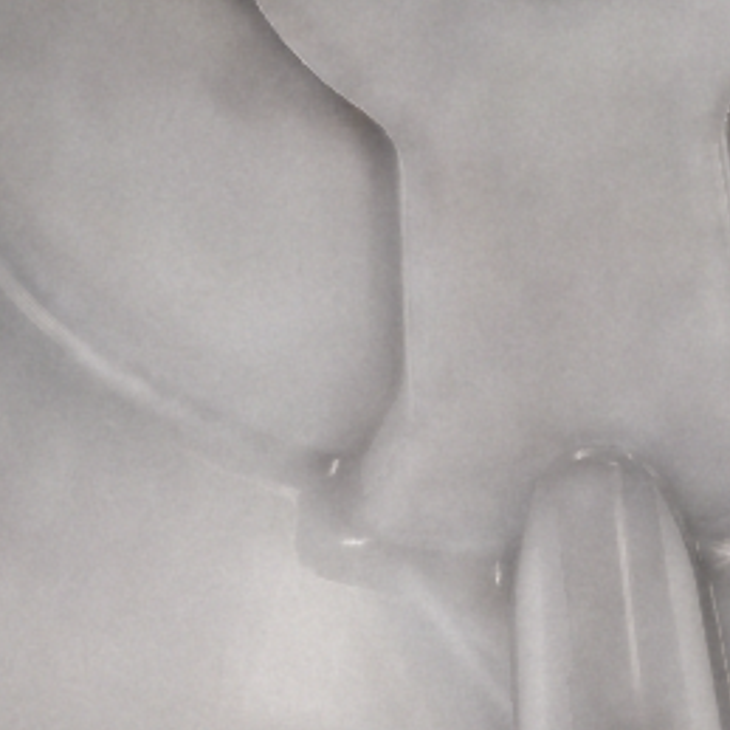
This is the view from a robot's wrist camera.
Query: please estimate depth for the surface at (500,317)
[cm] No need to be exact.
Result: About 11 cm
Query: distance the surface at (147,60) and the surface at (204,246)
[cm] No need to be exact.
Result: About 3 cm
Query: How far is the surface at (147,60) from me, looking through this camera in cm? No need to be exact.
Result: About 12 cm
